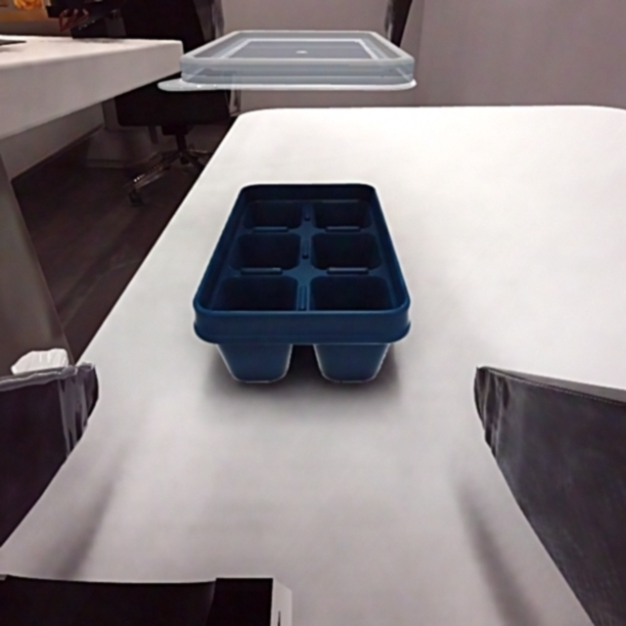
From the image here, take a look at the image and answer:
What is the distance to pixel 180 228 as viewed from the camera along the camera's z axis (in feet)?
0.834

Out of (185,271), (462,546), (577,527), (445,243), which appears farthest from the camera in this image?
(445,243)

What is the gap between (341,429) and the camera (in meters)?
0.131

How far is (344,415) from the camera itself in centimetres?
13.6

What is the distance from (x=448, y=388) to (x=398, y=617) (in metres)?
0.071

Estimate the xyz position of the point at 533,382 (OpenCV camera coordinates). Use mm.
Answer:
(39, 12, 79)

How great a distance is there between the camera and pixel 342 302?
0.160m

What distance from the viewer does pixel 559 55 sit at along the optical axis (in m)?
1.245

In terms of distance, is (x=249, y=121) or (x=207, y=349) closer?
(x=207, y=349)

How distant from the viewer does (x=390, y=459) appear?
0.123 m

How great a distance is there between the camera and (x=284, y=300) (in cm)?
16.0

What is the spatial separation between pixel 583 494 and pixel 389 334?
2.63 inches

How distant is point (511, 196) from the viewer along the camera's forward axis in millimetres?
292

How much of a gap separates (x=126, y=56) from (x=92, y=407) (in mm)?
324

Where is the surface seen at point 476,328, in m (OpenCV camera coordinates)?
(0.063, 0.006, 0.172)

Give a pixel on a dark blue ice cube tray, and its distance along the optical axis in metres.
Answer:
[327,235], 0.187 metres

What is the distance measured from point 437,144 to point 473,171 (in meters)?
0.083

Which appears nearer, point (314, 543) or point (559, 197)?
point (314, 543)
